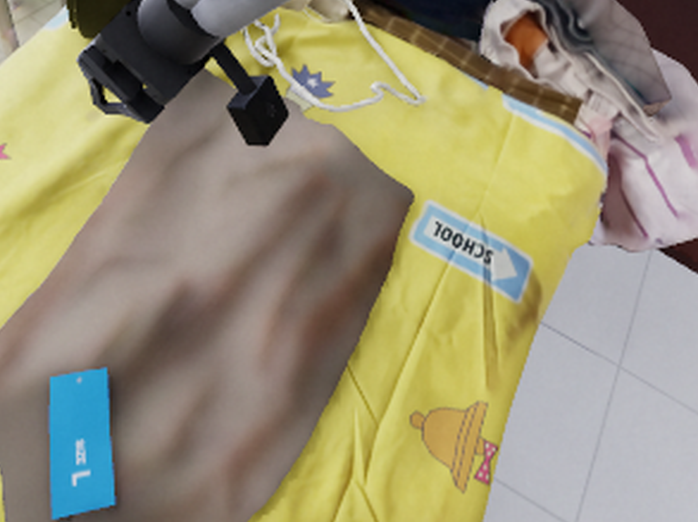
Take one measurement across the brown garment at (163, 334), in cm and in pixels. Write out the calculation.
Real size ≈ 26.9 cm
Edge pixels: (62, 256), (306, 445)
Size in pixels = √((306 - 62)² + (445 - 256)²) = 309 px
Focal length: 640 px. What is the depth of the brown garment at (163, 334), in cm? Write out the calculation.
Distance from the camera = focal length × real size / size in pixels = 640 × 26.9 / 309 = 55.7 cm
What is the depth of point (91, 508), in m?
0.474
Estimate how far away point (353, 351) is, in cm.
58.6
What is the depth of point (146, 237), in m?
0.592
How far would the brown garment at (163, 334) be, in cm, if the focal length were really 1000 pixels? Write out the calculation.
Distance from the camera = focal length × real size / size in pixels = 1000 × 26.9 / 309 = 87.1 cm
